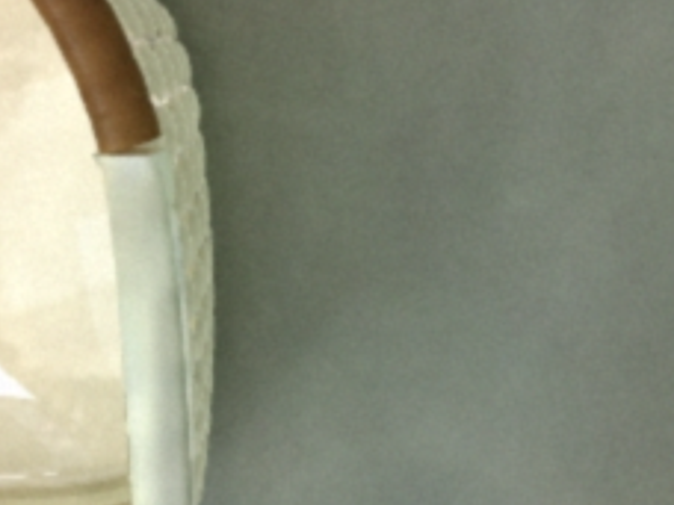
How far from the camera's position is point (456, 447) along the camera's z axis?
1.123 ft

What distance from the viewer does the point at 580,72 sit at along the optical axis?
309 mm

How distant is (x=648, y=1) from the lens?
0.994 ft

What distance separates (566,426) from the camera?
1.107 feet

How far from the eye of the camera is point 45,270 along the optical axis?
32.8 centimetres

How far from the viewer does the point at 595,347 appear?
330 mm

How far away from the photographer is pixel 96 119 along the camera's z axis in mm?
165

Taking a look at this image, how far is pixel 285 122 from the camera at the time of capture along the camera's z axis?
1.049 ft

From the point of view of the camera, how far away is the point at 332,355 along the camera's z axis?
33.7 centimetres
